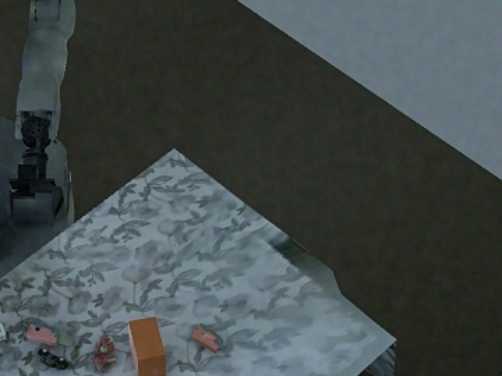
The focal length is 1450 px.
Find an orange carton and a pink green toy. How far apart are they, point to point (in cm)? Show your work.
Orange carton: at (154, 357), depth ≈ 310.8 cm
Pink green toy: at (53, 333), depth ≈ 325.9 cm
Gap in the image plane ≈ 22.1 cm
Depth gap = 325.9 − 310.8 = 15.1 cm
Distance = √(gap in the image plane² + depth gap²) = √(22.1² + 15.1²) = 26.8 cm
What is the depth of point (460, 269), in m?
4.223
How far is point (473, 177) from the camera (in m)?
4.447
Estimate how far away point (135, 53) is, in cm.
487.4
